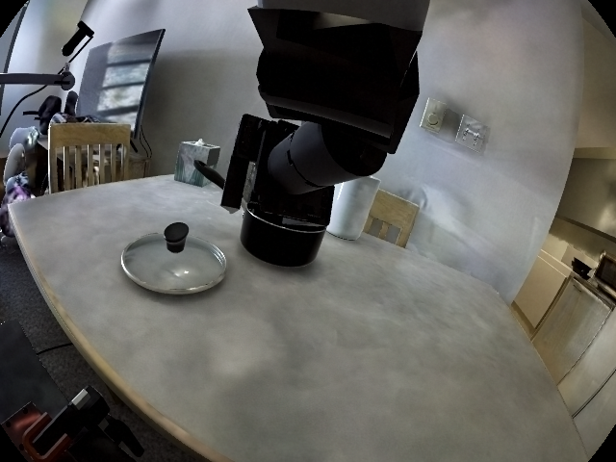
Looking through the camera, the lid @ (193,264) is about 32.7 centimeters away.
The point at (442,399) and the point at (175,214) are 60.3 centimeters apart.
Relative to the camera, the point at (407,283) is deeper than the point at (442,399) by 30.3 centimeters.
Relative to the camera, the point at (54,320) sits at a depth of 70.9 centimeters.
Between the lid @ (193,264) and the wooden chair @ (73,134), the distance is 92.5 centimeters.
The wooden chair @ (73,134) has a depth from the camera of 62.5 centimeters.
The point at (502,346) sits 37.1 centimeters from the camera.
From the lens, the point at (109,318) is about 20.9 centimeters away.
